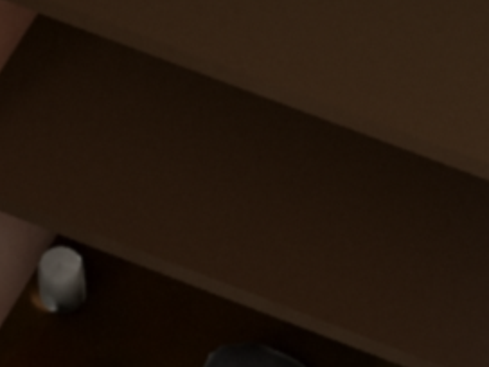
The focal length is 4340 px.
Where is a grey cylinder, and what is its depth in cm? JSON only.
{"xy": [69, 288], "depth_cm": 450.3}
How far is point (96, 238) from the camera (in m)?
4.146
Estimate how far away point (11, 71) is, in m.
4.246
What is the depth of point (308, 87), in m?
3.817
